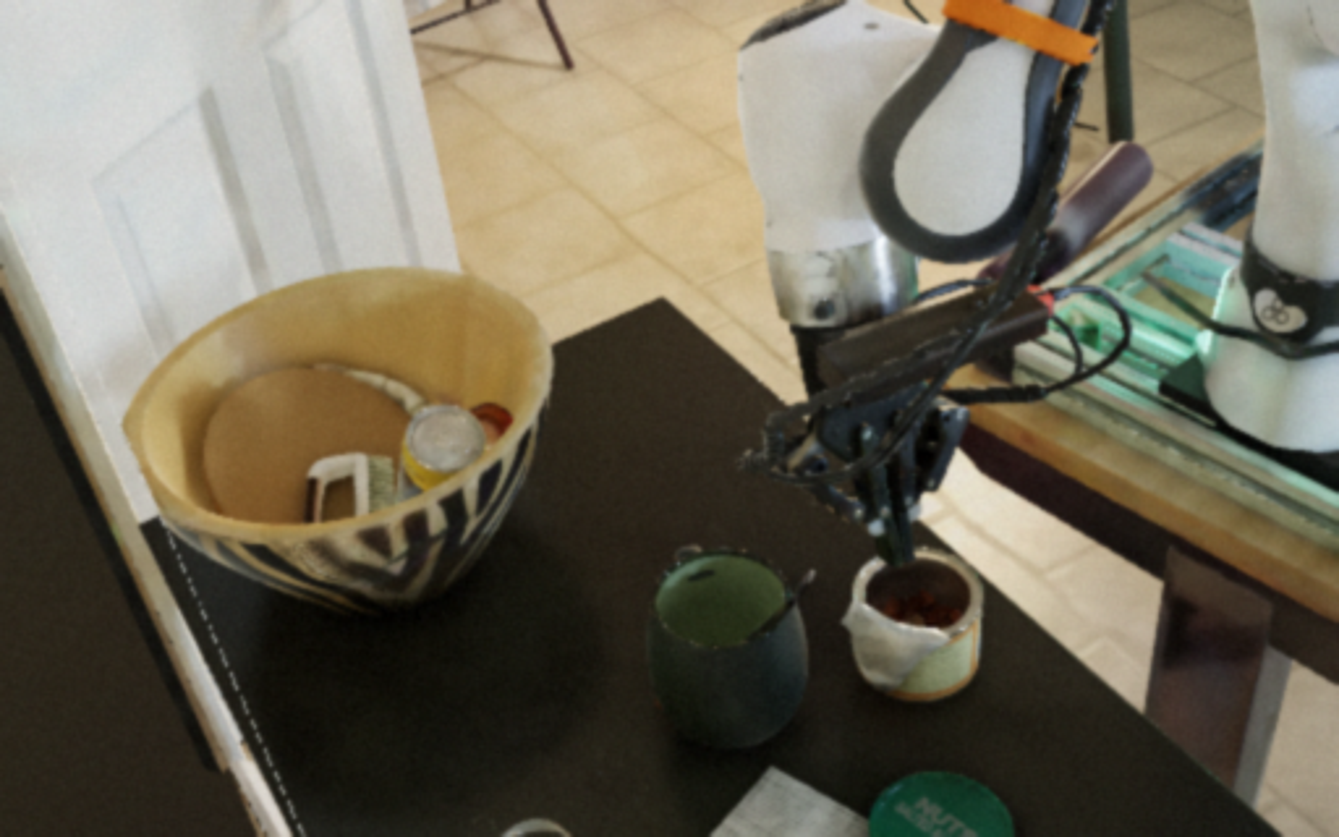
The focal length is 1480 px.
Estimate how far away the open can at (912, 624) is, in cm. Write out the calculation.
Physical span ~ 9.0 cm
Opposite edges: (842, 619), (980, 629)
Span in the image = sqrt((980 - 842)**2 + (629 - 619)**2) = 138 px
Distance = focal length * physical span / span in the image = 1480 * 9.0 / 138 = 96.5 cm
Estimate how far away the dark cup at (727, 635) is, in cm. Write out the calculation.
Physical span ~ 12.6 cm
Opposite edges: (727, 549), (727, 747)
Span in the image = 747 - 549 = 198 px
Distance = focal length * physical span / span in the image = 1480 * 12.6 / 198 = 94.2 cm
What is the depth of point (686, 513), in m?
1.152
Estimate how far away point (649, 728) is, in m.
0.993
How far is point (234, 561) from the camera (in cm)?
99.1
